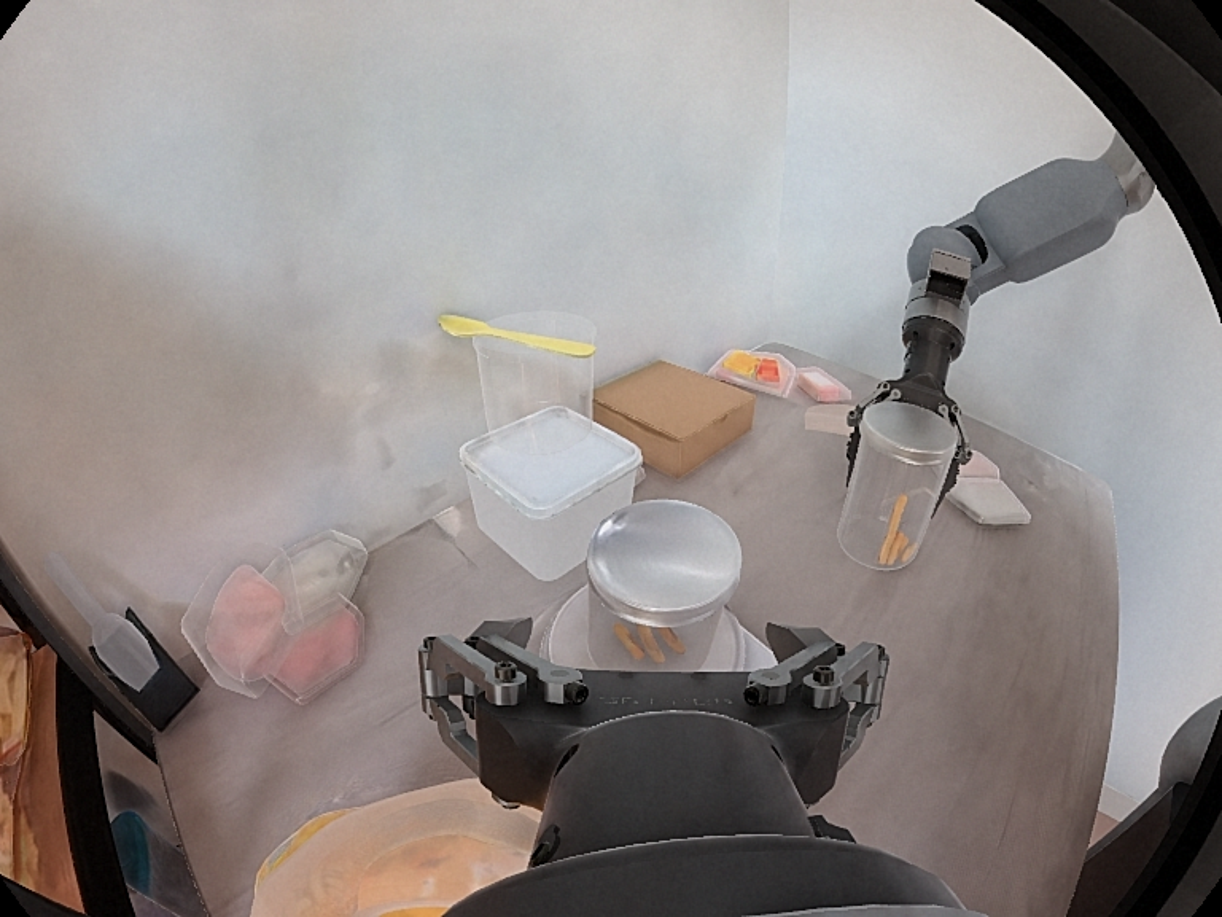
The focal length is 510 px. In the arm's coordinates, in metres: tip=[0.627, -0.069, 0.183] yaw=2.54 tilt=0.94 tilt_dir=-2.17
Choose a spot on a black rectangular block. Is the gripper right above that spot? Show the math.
Black rectangular block: at (159, 702)
Going straight down, the gripper lands at: (639, 739)
Gap right in the image ≈ -0.395 m
Gap up in the image ≈ -0.053 m (measured in the arm's xy plane; from this camera angle, the point appears above the landing spot)
Image right, in the arm's axes = (cos(yaw), sin(yaw)) = (cos(2.54), sin(2.54)) = (-0.824, 0.566)
Image up, in the arm's axes = (-sin(yaw), cos(yaw)) = (-0.566, -0.824)
Move = gap right · image right + gap up · image up = -0.395 · (-0.824, 0.566) + (-0.053) · (-0.566, -0.824) = (0.355, -0.180) m
Goal = tip + move = (0.627, -0.069) + (0.355, -0.180) = (0.982, -0.249) m
Length of the move = √(0.355² + (-0.180)²) = 0.398 m
Lined up (within 0.02 m)? 0.398 ≥ 0.02, so no
